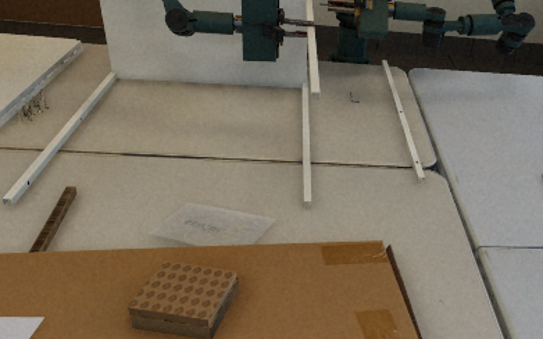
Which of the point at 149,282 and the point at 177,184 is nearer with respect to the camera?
the point at 149,282

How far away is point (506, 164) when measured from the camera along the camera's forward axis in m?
1.14

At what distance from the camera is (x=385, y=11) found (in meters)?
1.30

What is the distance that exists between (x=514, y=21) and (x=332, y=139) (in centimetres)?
65.2

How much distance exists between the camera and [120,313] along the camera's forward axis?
2.371 ft

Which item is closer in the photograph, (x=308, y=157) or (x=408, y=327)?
(x=408, y=327)

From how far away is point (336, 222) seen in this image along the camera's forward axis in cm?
96.2

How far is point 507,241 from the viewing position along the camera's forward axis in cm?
91.1

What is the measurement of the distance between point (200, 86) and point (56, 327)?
2.814ft

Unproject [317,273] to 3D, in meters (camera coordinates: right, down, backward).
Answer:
(0.073, 0.159, -0.787)

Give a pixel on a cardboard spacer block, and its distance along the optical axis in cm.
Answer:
(139, 321), 68.8 cm

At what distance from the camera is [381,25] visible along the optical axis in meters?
1.29

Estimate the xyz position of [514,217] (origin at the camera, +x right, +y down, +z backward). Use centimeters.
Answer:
(49.3, 9.8, -97.0)

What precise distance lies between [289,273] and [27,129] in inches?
29.48

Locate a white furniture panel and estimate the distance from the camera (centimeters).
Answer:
(214, 53), 141.6 centimeters

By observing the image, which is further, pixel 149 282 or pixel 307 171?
pixel 307 171

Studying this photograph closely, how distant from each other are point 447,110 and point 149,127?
77.7 centimetres

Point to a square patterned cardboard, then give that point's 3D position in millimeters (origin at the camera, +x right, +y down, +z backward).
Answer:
(203, 286), at (-86, 157, -713)

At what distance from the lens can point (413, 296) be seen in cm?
80.4

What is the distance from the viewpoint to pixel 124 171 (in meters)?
1.10
